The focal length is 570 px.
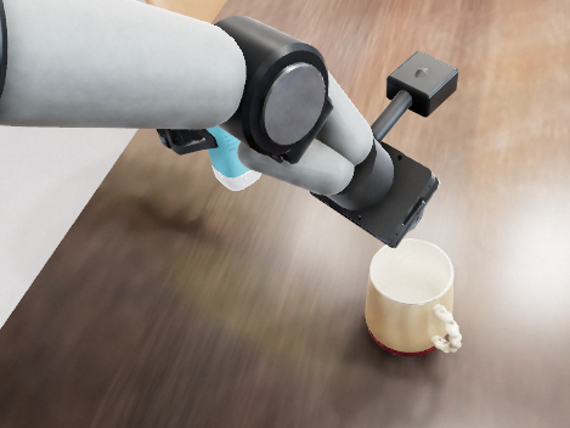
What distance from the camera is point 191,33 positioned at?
0.268 m

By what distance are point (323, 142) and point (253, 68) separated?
0.118m

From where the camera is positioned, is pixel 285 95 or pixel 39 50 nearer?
pixel 39 50

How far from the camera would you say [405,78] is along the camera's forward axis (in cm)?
44.6

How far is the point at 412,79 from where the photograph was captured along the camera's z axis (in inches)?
17.48

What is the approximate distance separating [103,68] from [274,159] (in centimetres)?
16.8

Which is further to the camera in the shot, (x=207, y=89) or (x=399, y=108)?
(x=399, y=108)

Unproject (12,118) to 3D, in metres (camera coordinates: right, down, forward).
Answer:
(-0.105, -0.036, 0.225)

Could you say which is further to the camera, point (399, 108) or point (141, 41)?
point (399, 108)

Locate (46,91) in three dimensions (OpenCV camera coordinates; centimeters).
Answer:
(-9.0, -4.6, 22.0)

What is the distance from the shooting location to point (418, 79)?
1.453ft

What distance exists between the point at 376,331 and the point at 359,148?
0.254 meters

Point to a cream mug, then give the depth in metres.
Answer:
(407, 280), 0.633 metres

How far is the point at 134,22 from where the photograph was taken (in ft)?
0.802

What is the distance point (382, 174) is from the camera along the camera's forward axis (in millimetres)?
425

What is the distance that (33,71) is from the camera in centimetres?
21.3

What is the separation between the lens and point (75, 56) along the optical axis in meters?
0.222

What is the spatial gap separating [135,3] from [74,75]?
2.07 inches
